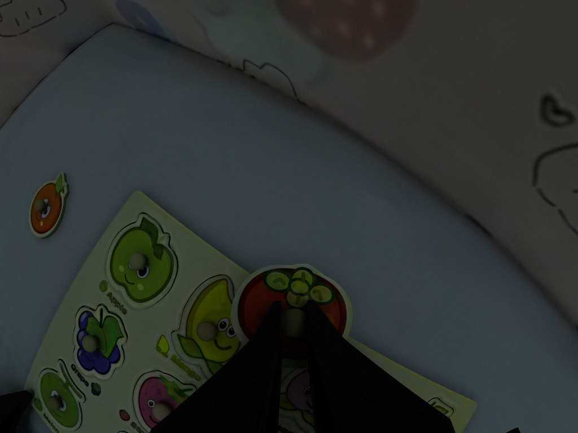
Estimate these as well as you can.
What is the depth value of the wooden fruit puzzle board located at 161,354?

About 14.0 centimetres

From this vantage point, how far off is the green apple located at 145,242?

About 16.3 centimetres

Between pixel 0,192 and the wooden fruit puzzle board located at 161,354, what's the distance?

About 28.6 centimetres

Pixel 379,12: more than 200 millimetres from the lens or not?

No

